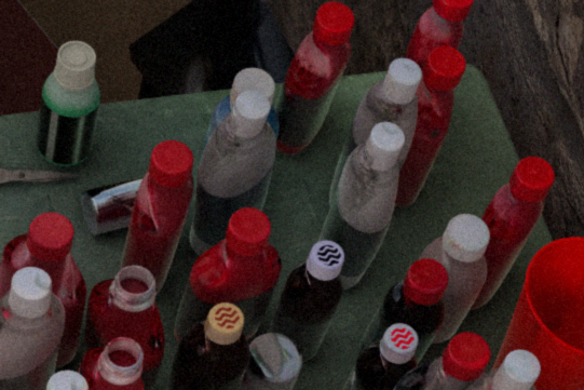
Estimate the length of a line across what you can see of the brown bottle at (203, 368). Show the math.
Real size ≈ 5.2 cm
Edge pixels: (173, 357), (241, 382)
Apparent size = √((241 - 173)² + (382 - 357)²) = 72 px
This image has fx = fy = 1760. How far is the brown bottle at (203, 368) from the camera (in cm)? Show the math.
Distance from the camera = focal length · real size / apparent size = 1760 · 5.2 / 72 = 127.1 cm
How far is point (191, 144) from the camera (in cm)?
147.6
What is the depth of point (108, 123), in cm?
146.9
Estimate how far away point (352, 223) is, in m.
1.340
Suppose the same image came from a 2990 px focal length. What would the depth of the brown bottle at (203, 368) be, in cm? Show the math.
Distance from the camera = focal length · real size / apparent size = 2990 · 5.2 / 72 = 215.9 cm
